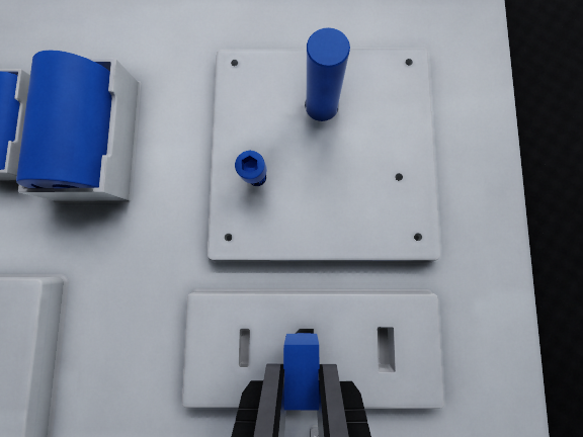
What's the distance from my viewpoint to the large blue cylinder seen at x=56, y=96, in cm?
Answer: Close to 12.8 cm.
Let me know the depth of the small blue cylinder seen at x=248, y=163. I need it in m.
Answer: I'd estimate 0.130 m.
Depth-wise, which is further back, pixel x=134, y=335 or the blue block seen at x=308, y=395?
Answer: Pixel x=134, y=335 is farther.
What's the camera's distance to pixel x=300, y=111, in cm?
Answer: The camera is 14.8 cm from pixel x=300, y=111.
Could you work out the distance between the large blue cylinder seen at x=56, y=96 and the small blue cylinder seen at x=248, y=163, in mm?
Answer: Roughly 85 mm.
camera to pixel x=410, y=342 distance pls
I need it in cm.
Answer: Maybe 13.1 cm.
